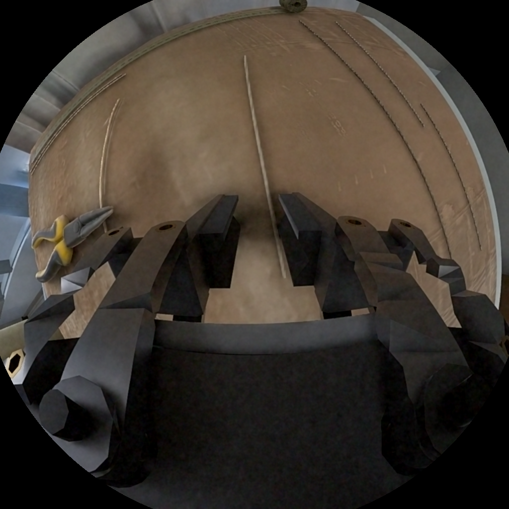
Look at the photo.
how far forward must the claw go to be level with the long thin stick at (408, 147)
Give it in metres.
0.034 metres along the approach axis.

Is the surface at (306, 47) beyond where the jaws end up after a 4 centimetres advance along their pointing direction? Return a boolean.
True

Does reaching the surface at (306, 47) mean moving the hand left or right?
Pretty sure it's right.

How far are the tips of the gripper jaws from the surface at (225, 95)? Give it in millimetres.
Roughly 99 millimetres.

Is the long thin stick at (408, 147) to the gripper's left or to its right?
Right, judging by the image.

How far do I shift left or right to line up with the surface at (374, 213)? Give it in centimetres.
8.1 centimetres to the right to line up with the surface at (374, 213).

